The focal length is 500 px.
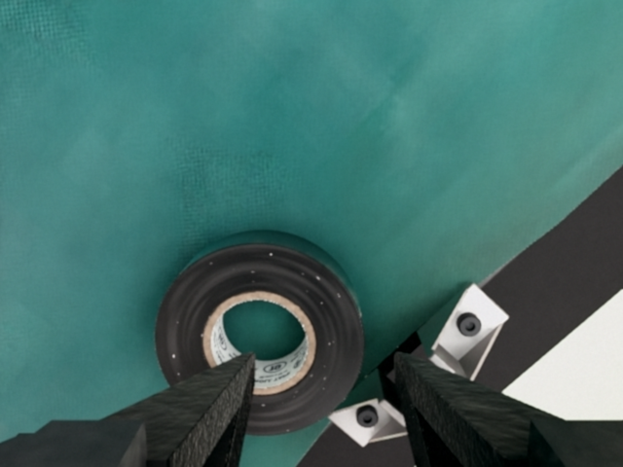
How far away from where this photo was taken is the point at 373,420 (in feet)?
0.607

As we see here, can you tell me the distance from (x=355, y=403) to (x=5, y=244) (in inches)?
5.42

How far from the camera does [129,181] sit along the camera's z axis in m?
0.172

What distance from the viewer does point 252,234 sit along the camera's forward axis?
168mm

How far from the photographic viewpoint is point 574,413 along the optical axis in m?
0.292

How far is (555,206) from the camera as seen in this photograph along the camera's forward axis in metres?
0.172

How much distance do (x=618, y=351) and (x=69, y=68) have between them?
30.4 cm

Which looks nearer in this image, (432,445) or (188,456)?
(188,456)

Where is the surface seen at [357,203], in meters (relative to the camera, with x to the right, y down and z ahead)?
(0.016, -0.010, 0.173)

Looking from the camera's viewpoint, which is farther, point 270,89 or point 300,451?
point 300,451

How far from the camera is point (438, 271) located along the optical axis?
0.178 meters

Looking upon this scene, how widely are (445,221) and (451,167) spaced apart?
0.019 meters

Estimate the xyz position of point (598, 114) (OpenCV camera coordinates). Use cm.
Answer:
(9.4, -3.9, 16.4)

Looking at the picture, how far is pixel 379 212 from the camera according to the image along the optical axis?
0.569 feet

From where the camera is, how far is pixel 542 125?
165 mm

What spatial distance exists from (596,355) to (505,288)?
0.089 meters

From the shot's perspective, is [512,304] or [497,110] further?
[512,304]
